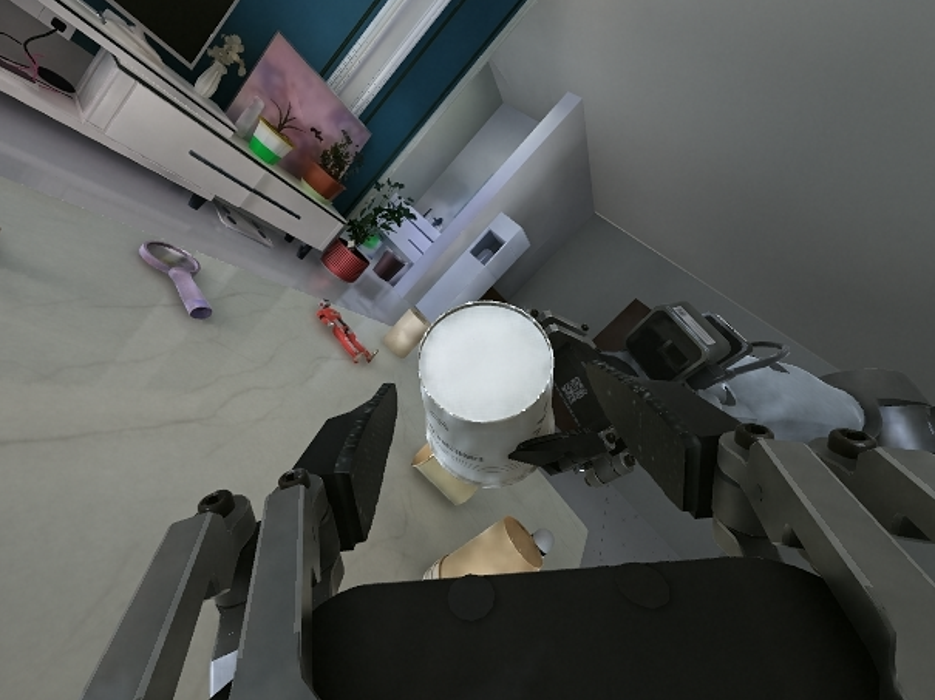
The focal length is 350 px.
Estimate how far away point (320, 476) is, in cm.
7.3
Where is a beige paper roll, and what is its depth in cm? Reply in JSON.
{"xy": [411, 323], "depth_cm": 80.1}
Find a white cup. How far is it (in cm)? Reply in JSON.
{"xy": [509, 387], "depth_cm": 13.1}
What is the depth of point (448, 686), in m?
0.03
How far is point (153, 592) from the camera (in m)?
0.04
